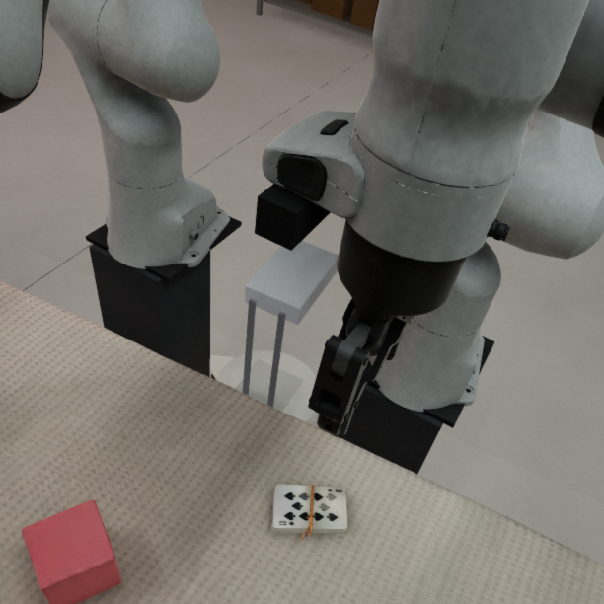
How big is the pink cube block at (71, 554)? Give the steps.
Actual size ≈ 9.3 cm
Edge pixels: (55, 514), (89, 597)
Apparent size = √((89 − 55)² + (597 − 514)²) = 90 px
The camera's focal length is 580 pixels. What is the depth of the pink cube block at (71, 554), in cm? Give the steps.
Depth = focal length × actual size / apparent size = 580 × 9.3 / 90 = 59.9 cm
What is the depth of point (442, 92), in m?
0.244
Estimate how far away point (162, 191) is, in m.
0.865
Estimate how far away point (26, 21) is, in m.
0.432
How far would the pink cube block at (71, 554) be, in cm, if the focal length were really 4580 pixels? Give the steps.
Depth = focal length × actual size / apparent size = 4580 × 9.3 / 90 = 473.3 cm
